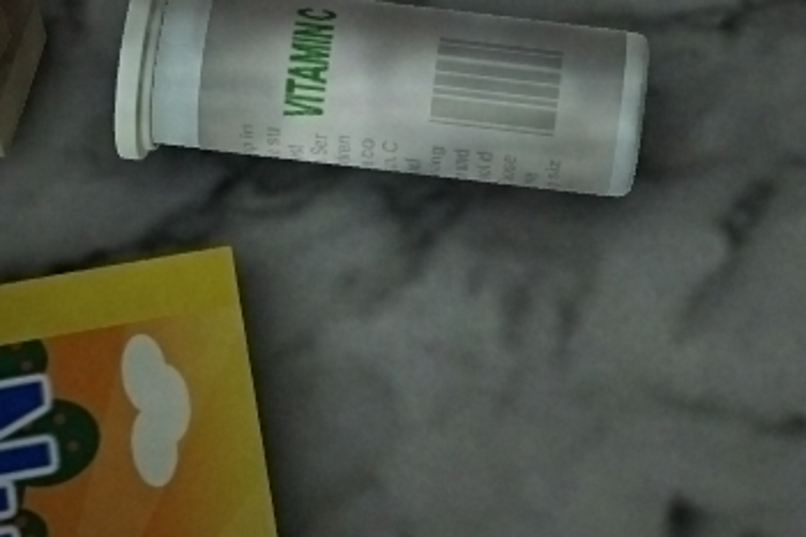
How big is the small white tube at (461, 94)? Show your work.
Physical size ≈ 8.0 cm
Edge pixels: (156, 59), (642, 116)
Apparent size = √((642 - 156)² + (116 - 59)²) = 489 px
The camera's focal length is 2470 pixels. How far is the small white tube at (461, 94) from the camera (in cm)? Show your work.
Depth = focal length · physical size / apparent size = 2470 · 8.0 / 489 = 40.4 cm
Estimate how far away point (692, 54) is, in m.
0.442
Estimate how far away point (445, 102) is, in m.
0.405
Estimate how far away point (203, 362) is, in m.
0.403
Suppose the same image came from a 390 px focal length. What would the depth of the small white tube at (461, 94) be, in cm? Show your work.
Depth = focal length · physical size / apparent size = 390 · 8.0 / 489 = 6.4 cm
